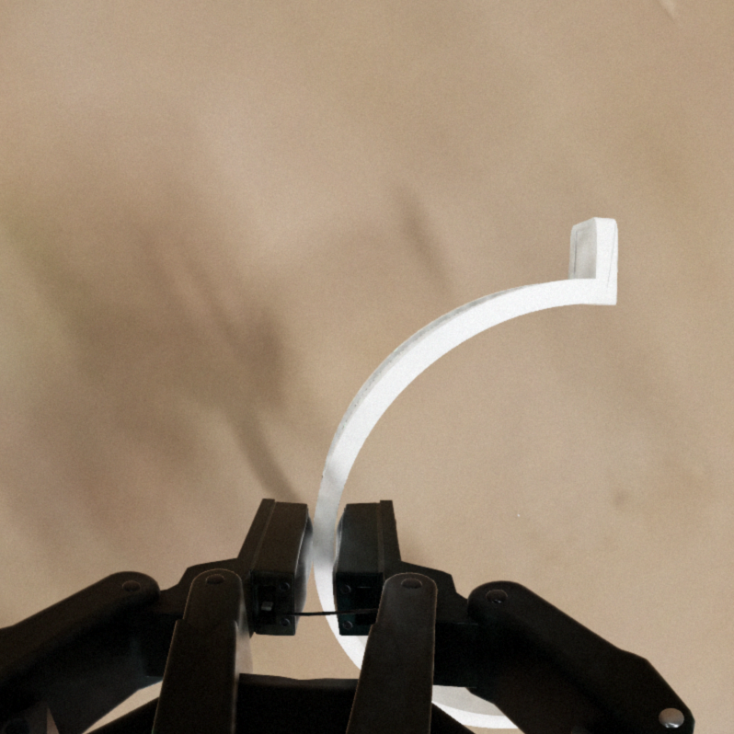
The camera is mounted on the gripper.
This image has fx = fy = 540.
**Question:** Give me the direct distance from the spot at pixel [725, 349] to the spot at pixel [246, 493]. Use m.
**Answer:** About 0.297 meters

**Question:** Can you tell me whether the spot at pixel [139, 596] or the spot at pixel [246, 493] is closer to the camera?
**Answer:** The spot at pixel [139, 596]

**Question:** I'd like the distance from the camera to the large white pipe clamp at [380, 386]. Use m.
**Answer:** About 0.148 meters

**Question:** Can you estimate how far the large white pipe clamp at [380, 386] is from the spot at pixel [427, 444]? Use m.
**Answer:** About 0.149 meters

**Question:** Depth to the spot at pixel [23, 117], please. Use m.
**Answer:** About 0.257 meters

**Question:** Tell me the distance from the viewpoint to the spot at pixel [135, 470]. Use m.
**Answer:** About 0.292 meters

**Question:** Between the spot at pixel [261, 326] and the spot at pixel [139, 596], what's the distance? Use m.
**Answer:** About 0.188 meters

